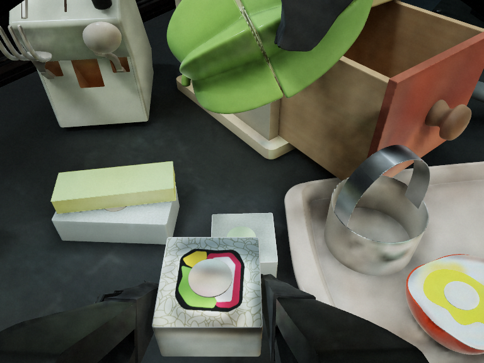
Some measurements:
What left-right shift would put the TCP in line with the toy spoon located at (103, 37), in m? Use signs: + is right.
-0.081
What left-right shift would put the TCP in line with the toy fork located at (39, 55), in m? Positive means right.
-0.130
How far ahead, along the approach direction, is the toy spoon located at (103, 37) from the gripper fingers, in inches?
5.7
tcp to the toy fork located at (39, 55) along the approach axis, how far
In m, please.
0.156
